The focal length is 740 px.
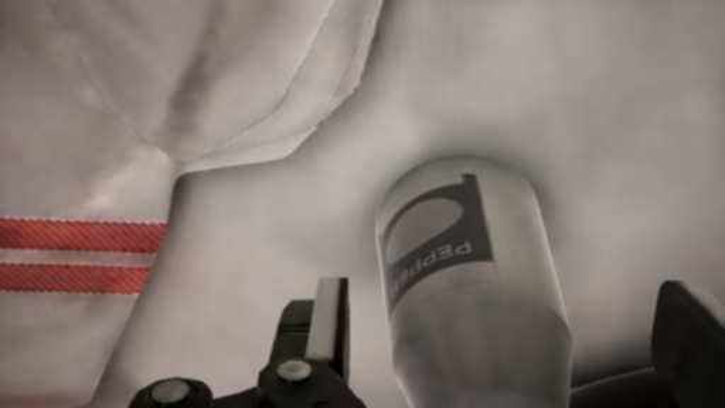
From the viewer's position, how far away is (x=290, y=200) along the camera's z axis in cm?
19.7

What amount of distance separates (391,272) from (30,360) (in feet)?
0.39

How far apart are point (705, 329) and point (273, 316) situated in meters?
0.12

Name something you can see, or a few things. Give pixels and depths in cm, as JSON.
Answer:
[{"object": "light grey container", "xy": [475, 221], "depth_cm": 16.7}]

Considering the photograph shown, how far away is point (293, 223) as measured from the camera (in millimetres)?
201

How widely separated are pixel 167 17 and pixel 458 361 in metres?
0.09

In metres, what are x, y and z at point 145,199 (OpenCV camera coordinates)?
(-0.055, -0.001, 0.186)

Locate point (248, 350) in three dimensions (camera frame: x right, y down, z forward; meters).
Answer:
(-0.035, 0.045, 0.229)

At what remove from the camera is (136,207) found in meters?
0.19

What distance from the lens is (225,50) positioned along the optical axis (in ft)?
0.53

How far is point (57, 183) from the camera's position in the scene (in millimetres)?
183

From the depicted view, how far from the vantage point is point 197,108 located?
0.17m

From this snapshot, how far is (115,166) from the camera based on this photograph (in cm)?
18.1

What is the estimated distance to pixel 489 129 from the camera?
7.29 inches

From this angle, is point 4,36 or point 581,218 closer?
point 4,36

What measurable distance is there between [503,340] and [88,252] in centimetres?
11.3

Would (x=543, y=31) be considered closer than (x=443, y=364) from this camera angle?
No

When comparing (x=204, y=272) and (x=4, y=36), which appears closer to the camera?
(x=4, y=36)
